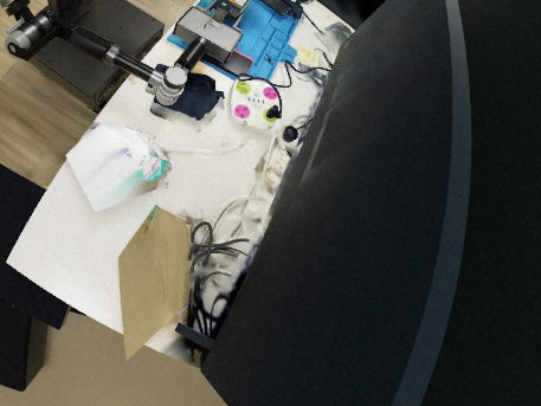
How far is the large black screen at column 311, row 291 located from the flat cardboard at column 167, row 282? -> 35.9cm
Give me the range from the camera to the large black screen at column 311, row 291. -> 41.3cm
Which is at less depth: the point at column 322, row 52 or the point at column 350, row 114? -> The point at column 350, row 114
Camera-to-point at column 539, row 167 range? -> 35.6cm
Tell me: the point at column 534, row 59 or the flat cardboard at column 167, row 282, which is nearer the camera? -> The point at column 534, row 59
